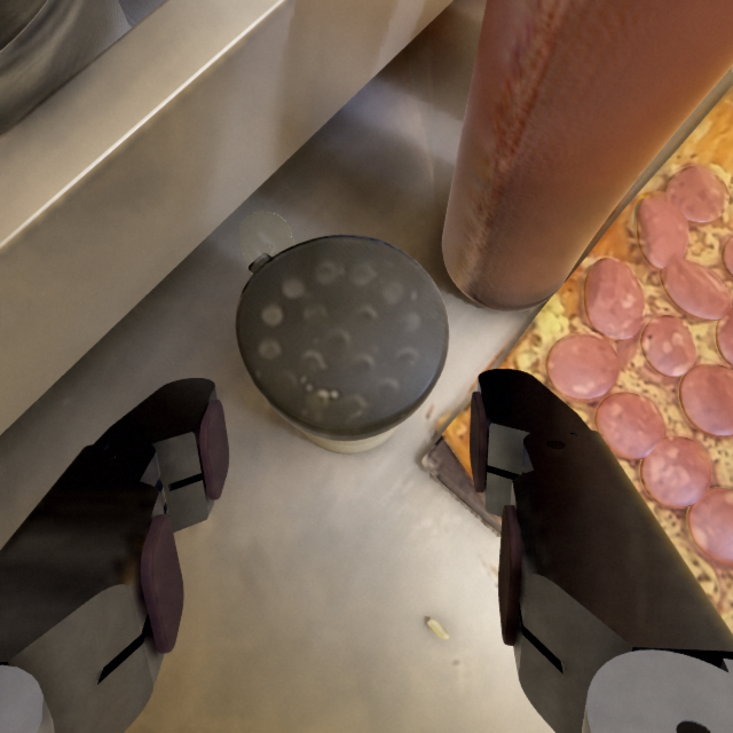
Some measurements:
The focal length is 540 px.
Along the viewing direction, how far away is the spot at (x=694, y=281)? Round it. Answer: The spot at (x=694, y=281) sits 29 cm from the camera.
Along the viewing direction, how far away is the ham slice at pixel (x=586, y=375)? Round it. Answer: The ham slice at pixel (x=586, y=375) sits 28 cm from the camera.
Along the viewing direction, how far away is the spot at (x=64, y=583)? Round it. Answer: The spot at (x=64, y=583) sits 11 cm from the camera.
